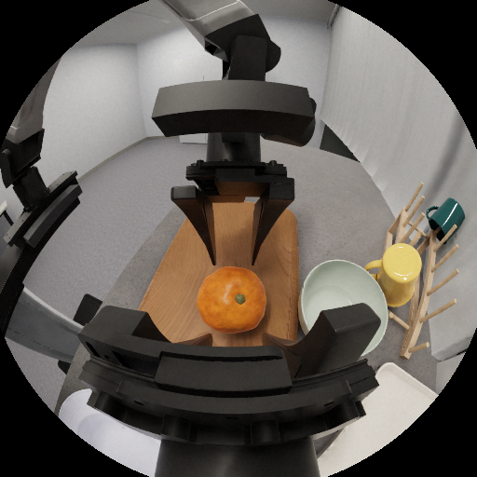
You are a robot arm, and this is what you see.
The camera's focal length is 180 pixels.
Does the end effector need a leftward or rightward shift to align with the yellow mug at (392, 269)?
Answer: right
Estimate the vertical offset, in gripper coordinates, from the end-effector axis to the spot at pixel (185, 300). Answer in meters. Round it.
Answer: down: 0.02
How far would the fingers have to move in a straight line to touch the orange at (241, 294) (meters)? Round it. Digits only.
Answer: 0.04
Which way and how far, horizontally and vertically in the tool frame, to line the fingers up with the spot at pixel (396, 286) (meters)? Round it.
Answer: right: 0.20, then up: 0.02
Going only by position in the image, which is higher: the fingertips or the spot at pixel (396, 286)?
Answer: the spot at pixel (396, 286)
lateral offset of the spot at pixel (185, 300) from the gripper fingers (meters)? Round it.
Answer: left: 0.07
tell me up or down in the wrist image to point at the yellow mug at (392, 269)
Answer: up
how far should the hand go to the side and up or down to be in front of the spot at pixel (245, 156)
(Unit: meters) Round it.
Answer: right: 0.01, then up: 0.15
